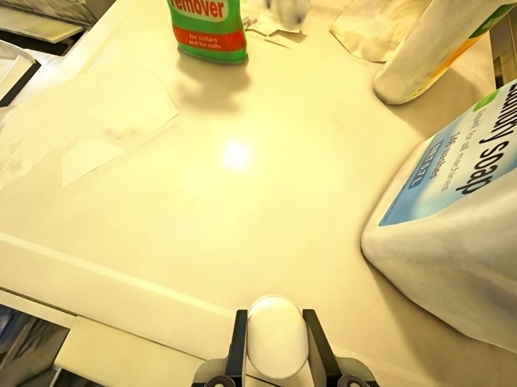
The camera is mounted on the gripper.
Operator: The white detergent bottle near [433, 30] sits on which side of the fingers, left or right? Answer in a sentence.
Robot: The lateral correction needed for the white detergent bottle near [433, 30] is to the right.
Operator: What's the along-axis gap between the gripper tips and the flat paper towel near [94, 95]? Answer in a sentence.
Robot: The along-axis distance from the fingertips to the flat paper towel near [94, 95] works out to 187 mm.
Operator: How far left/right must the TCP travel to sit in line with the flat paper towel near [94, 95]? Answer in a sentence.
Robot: The side-to-side move that centers the gripper on the flat paper towel near [94, 95] is 251 mm to the left.
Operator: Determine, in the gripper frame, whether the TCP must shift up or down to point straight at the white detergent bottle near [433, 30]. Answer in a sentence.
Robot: In the gripper's own frame, pointing straight at the white detergent bottle near [433, 30] requires the gripper to move up.
